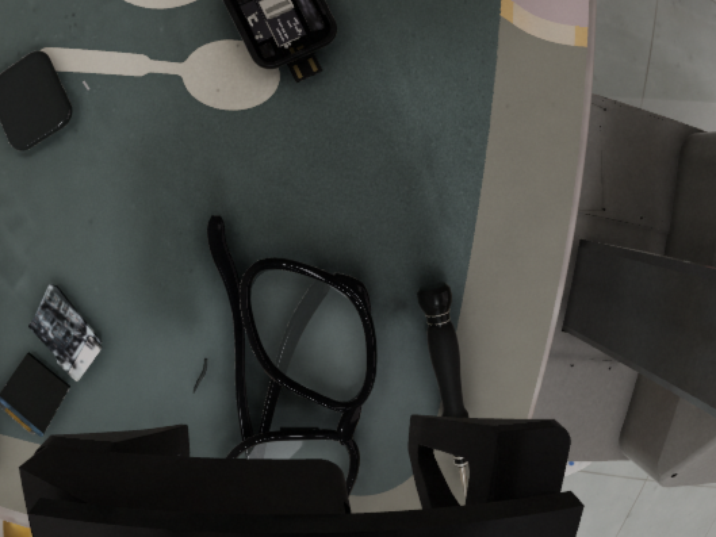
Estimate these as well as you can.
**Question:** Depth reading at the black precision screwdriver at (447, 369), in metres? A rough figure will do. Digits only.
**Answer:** 0.24

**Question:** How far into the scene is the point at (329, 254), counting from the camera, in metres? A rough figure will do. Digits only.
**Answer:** 0.24

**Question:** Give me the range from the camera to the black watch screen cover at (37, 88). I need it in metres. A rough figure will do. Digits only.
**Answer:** 0.21

